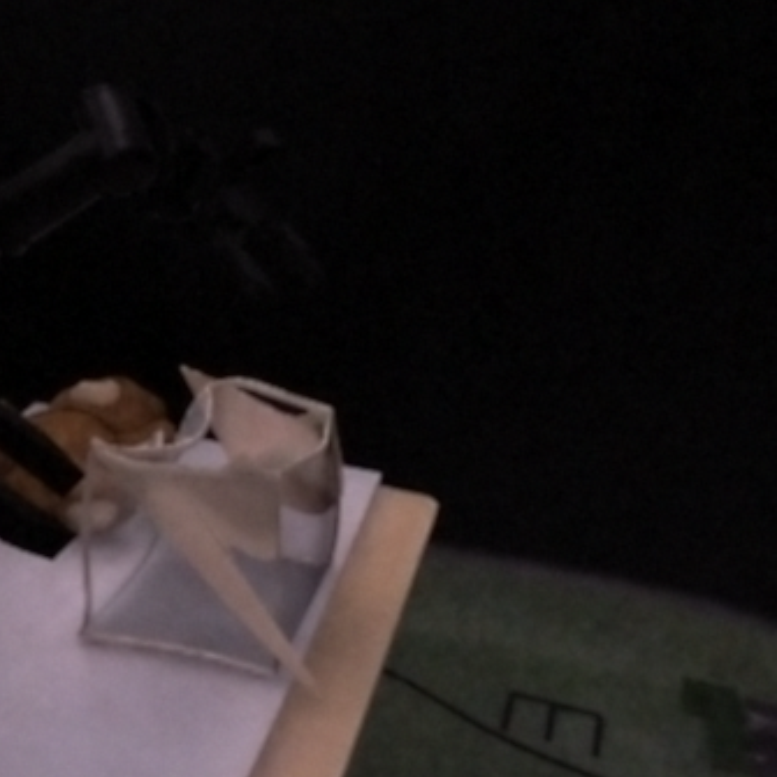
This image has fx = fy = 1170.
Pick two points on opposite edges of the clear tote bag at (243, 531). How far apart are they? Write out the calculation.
Physical span ≈ 28.7 cm
Edges: (83, 517), (335, 540)
Apparent span = √((335 − 83)² + (540 − 517)²) = 253 px
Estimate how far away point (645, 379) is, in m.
2.215
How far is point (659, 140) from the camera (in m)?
2.050
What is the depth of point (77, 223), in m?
2.278
